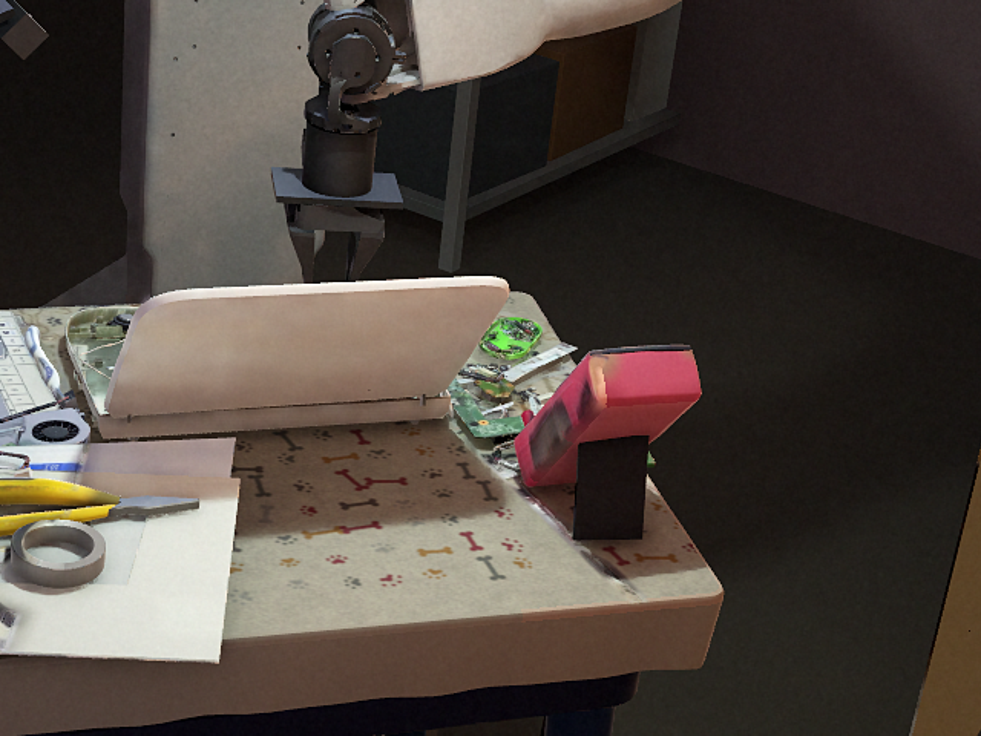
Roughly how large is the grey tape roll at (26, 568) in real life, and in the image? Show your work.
Real size ≈ 5.7 cm
Edges: (11, 554), (105, 554)
Size in the image = 105 − 11 = 94 px
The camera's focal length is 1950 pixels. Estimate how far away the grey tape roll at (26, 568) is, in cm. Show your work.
Distance from the camera = focal length × real size / size in the image = 1950 × 5.7 / 94 = 118.2 cm
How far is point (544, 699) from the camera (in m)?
1.38
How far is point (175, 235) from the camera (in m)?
1.94
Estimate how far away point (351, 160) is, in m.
1.56
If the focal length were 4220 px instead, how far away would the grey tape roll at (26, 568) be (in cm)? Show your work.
Distance from the camera = focal length × real size / size in the image = 4220 × 5.7 / 94 = 255.9 cm
